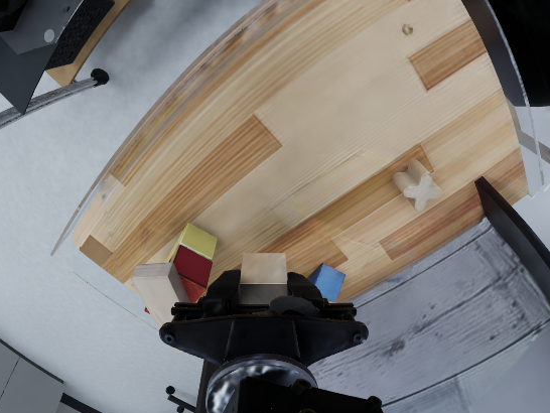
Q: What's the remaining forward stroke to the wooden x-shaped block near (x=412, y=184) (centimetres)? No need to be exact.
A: It's 1 cm.
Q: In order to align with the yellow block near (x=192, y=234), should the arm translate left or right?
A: Easy: left.
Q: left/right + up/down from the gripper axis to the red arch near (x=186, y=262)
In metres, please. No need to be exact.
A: The gripper should go 0.06 m left and 0.01 m up.
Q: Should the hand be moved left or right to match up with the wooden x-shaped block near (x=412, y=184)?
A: Right, no doubt.
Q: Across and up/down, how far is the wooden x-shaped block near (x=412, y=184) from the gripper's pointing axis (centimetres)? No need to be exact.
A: The in-plane displacement from the gripper axis to the wooden x-shaped block near (x=412, y=184) amounts to 11 cm right and 7 cm up.
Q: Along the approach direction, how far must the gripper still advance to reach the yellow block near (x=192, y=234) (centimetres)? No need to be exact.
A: Approx. 5 cm.
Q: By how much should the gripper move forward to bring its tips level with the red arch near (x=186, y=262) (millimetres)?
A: 16 mm along the approach axis.
